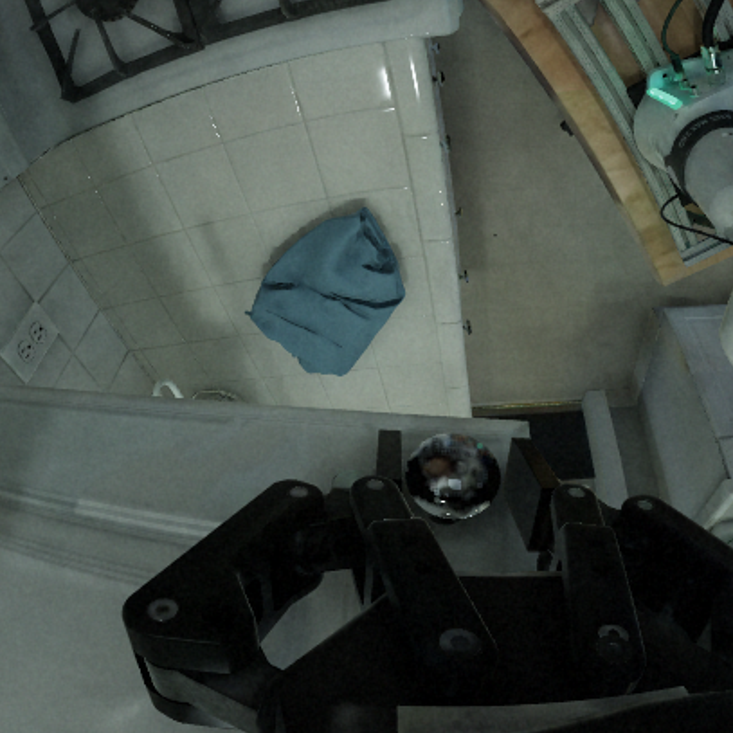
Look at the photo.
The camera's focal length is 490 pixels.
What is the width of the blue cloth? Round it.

21 cm.

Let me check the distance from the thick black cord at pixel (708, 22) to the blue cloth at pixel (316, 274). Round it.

61 cm.

